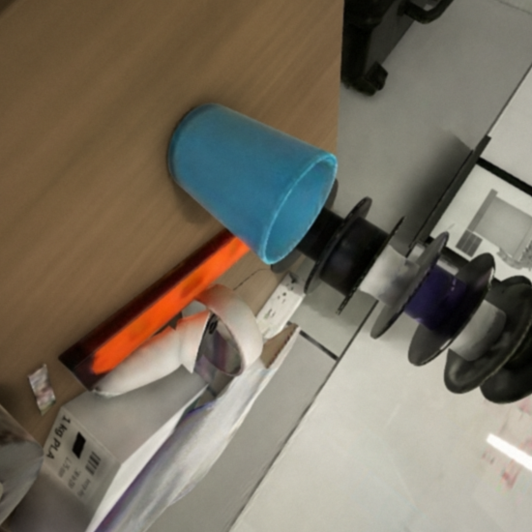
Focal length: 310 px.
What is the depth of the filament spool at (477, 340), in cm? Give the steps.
Actual size ≈ 19.7 cm
Endpoints: (445, 383), (523, 283)
Size in pixels = √((523 − 445)² + (383 − 283)²) = 127 px
Distance from the camera = focal length × actual size / size in pixels = 310 × 19.7 / 127 = 48.1 cm
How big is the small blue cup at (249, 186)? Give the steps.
Actual size ≈ 10.5 cm
Endpoints: (168, 150), (317, 216)
Size in pixels = √((317 − 168)² + (216 − 150)²) = 163 px
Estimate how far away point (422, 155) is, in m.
0.79
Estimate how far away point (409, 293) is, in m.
0.41
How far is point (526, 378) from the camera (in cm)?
43.7
